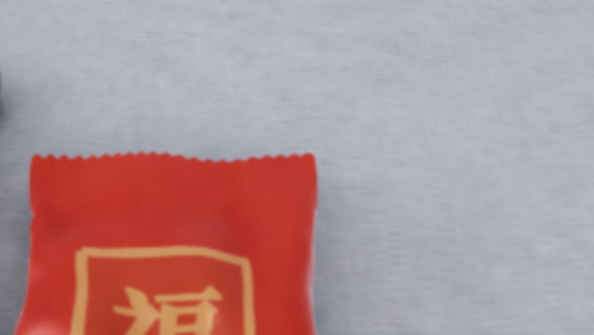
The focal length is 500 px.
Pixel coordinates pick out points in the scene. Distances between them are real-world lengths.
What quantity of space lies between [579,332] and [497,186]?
0.037 meters

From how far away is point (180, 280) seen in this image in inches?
3.01

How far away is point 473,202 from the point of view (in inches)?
5.20

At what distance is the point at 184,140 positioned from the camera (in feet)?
0.423

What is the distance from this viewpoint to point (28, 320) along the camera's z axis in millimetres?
69

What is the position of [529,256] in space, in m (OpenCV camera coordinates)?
(0.050, 0.021, 0.125)

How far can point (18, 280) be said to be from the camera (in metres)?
0.098

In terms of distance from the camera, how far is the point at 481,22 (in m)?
0.172

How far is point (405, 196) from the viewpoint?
130 millimetres

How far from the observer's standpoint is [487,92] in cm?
15.5

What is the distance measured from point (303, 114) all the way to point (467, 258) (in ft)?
0.175

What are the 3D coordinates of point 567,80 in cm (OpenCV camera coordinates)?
(7.1, -2.2, 16.2)

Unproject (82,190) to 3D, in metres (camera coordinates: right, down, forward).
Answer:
(-0.041, 0.004, 0.089)

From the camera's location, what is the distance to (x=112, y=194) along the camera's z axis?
8.9 cm

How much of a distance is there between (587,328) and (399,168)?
51 millimetres
